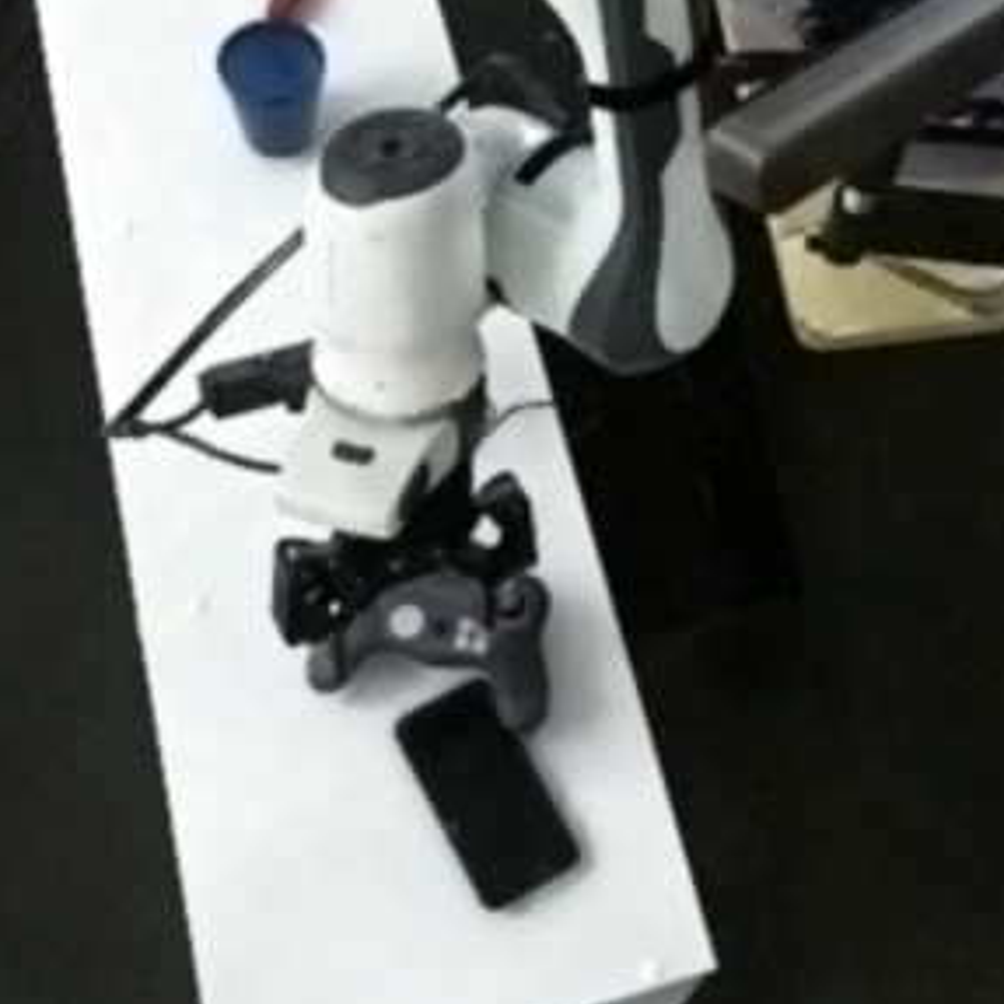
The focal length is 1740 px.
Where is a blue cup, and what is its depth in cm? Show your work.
Pixel: (288, 82)
Edges: (271, 17), (271, 156)
Apparent size = 156 - 17 = 139 px
Physical size: about 10.1 cm
Depth = focal length * physical size / apparent size = 1740 * 10.1 / 139 = 126.4 cm
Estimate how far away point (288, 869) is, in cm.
105.9
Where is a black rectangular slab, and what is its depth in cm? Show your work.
Pixel: (505, 827)
Edges: (437, 698), (538, 891)
Apparent size = sqrt((538 - 437)^2 + (891 - 698)^2) = 218 px
Physical size: about 13.7 cm
Depth = focal length * physical size / apparent size = 1740 * 13.7 / 218 = 109.3 cm
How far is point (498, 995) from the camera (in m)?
1.04
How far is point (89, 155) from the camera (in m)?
1.28
